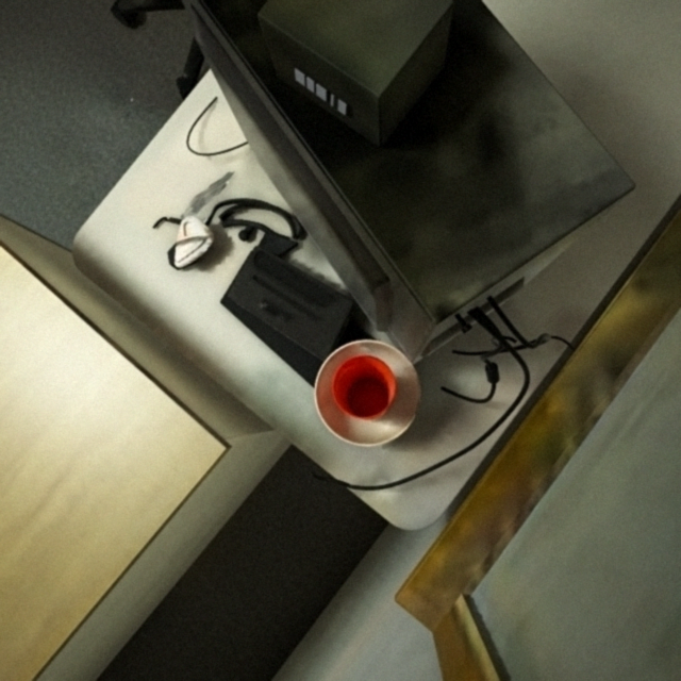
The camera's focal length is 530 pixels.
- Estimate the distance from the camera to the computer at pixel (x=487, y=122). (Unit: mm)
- 430 mm
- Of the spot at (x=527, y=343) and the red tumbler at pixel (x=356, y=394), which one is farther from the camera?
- The red tumbler at pixel (x=356, y=394)
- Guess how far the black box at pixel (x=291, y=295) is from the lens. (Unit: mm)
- 795 mm
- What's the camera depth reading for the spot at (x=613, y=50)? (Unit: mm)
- 864 mm
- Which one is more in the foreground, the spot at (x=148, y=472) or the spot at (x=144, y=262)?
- The spot at (x=148, y=472)
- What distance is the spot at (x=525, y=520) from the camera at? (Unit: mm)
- 582 mm
